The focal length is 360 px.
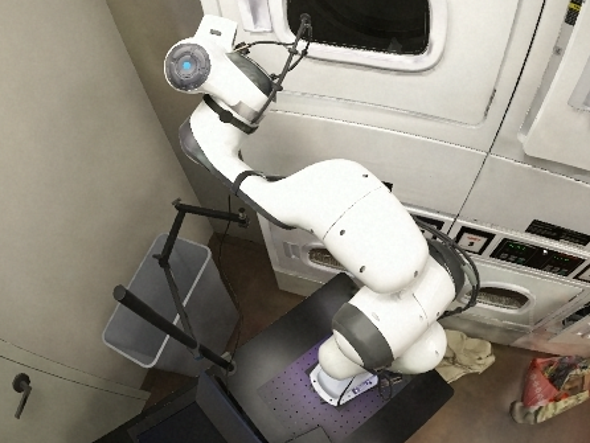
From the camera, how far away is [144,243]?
154.7 centimetres

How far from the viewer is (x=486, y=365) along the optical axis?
164.6 cm

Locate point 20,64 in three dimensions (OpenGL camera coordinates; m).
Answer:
(-0.754, 0.436, -0.726)

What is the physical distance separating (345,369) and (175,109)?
1.143 metres

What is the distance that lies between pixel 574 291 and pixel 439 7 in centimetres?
118.1

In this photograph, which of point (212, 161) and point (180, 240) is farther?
point (180, 240)

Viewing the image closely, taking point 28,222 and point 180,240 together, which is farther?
point 180,240

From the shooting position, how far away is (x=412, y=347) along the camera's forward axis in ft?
1.617

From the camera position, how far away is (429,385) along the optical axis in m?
1.052

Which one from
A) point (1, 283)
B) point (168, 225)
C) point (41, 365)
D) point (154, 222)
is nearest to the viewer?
point (1, 283)

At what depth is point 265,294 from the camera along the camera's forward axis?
82.83 inches

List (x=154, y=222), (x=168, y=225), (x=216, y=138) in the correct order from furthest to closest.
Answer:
(x=168, y=225) → (x=154, y=222) → (x=216, y=138)

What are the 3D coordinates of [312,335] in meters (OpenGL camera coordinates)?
(0.062, -0.384, -1.179)

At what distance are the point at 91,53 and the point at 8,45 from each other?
32.9cm

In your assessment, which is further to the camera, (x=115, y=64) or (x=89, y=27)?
(x=115, y=64)

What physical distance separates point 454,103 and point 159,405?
1.247 metres

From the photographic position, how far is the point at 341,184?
1.367 ft

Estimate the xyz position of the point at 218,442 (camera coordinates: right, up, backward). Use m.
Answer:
(-0.213, -0.641, -0.895)

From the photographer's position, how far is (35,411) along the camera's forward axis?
38.19 inches

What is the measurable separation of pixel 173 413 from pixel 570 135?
4.203ft

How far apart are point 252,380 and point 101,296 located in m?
0.716

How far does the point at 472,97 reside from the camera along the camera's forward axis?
66.2 centimetres

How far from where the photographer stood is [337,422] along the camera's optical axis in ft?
3.300
